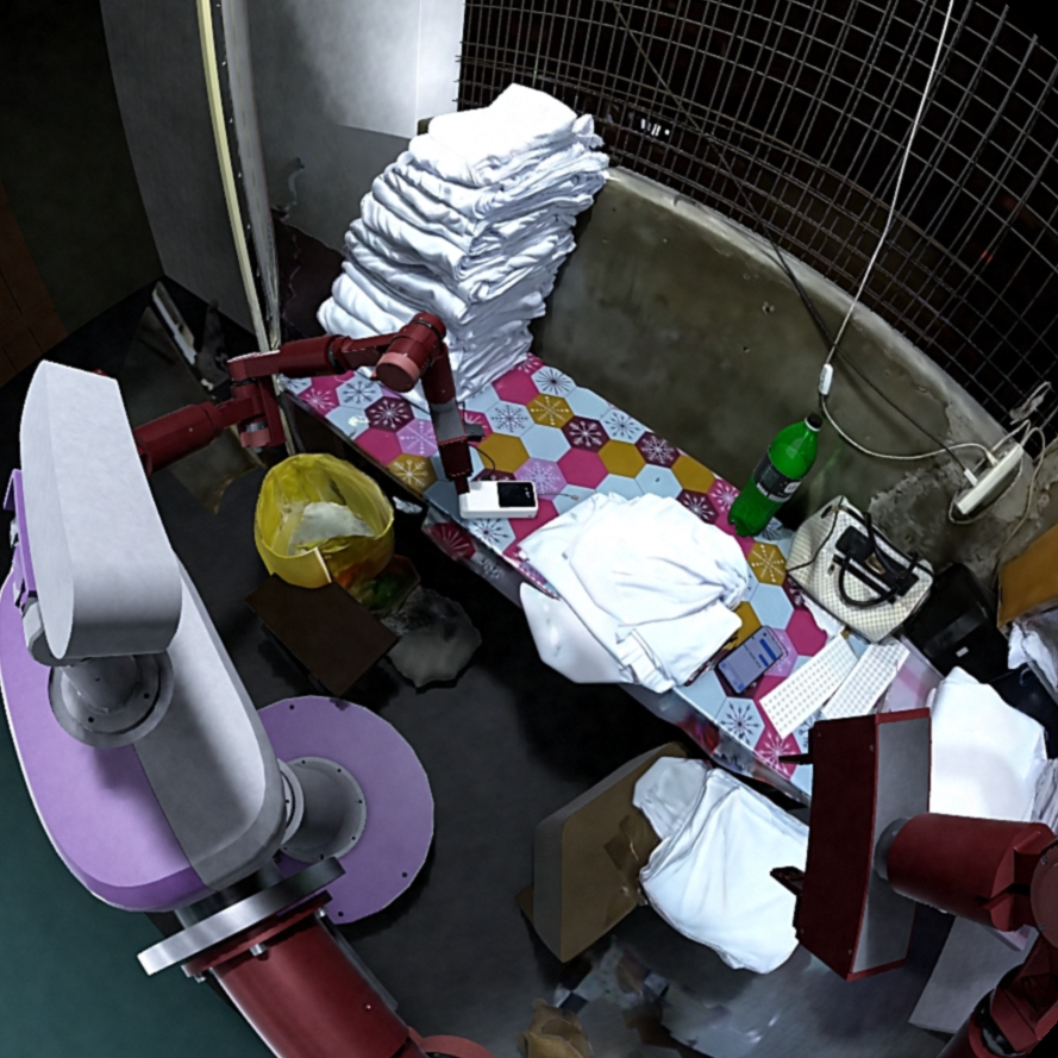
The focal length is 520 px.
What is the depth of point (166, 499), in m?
1.795
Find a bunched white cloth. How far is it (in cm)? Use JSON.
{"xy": [617, 564], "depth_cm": 85.4}
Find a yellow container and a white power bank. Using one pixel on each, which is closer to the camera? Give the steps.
Yellow container: at (315, 534), depth: about 123.7 cm
White power bank: at (501, 502), depth: about 94.8 cm
Depths: 94.8 < 123.7
Closer: white power bank
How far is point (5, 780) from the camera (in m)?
0.932
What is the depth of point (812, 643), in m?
0.876
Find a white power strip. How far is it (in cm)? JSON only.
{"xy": [997, 468], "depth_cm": 56.6}
